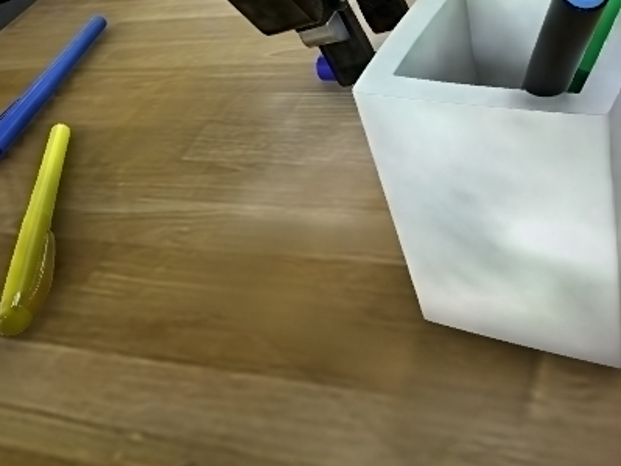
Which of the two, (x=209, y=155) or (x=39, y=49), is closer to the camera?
(x=209, y=155)

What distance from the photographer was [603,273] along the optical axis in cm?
19.1

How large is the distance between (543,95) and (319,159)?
17.9cm

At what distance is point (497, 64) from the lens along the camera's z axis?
23.8cm

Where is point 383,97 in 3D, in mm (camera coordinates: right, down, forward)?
(18, -34, 187)

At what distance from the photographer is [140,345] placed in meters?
0.290

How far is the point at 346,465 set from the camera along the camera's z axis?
0.227m

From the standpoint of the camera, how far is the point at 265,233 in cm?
31.4

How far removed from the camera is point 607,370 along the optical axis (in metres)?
0.219

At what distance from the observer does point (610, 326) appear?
0.671 feet

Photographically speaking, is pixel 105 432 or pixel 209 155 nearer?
pixel 105 432

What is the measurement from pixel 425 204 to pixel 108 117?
26.2 centimetres

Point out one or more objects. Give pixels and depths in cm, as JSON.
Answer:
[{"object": "white pen holder", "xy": [568, 214], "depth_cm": 18.2}, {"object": "blue pen", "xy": [81, 41], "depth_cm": 48.3}, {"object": "yellow highlighter", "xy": [50, 175], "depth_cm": 37.8}, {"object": "black marker", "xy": [570, 8], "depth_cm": 13.2}]

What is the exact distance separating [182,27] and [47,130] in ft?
0.349

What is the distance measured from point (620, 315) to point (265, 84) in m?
0.248

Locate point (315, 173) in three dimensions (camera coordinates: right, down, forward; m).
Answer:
(0.002, -0.026, 0.332)

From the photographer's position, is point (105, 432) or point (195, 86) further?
point (195, 86)

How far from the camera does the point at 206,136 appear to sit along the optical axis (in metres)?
0.380
